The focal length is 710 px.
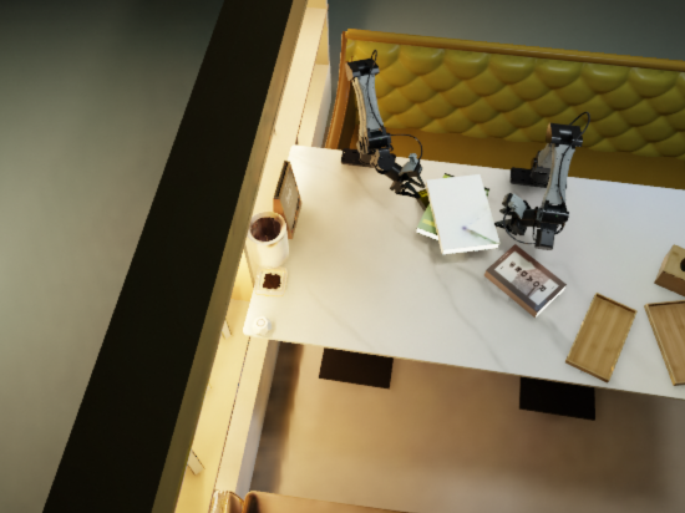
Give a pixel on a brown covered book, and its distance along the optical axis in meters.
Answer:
(531,284), 2.316 meters

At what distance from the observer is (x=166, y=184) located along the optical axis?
2.062 metres

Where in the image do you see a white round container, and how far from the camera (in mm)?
[273,234], 2413 mm

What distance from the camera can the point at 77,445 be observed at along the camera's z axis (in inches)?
65.49

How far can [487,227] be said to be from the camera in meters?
2.369

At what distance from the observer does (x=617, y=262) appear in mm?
2399

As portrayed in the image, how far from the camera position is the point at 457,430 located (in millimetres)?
2863

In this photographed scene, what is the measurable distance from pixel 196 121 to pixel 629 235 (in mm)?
1509

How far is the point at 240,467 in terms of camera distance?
252.9 centimetres

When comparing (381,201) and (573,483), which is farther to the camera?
(573,483)

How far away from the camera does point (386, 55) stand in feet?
9.346

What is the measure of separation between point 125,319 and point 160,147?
2001 millimetres

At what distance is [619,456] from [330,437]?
1.135m

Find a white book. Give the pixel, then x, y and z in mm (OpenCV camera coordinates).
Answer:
(467, 198), at (429, -199, 2431)

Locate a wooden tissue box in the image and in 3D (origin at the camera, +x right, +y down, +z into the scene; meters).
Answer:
(678, 264), at (1.078, 0.026, 2.293)

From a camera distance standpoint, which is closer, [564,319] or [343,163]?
[564,319]

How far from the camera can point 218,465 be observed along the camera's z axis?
2175 millimetres

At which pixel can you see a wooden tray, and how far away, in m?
(678, 356), 2.212 m

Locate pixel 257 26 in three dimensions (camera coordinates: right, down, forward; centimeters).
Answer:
(-29.3, -78.9, 241.3)

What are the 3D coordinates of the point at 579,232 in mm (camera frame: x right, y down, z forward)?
(821, -84, 2463)

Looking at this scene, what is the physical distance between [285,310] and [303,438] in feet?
2.528

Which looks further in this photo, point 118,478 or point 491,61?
point 491,61

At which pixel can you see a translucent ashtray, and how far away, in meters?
(265,275), 2.357 meters
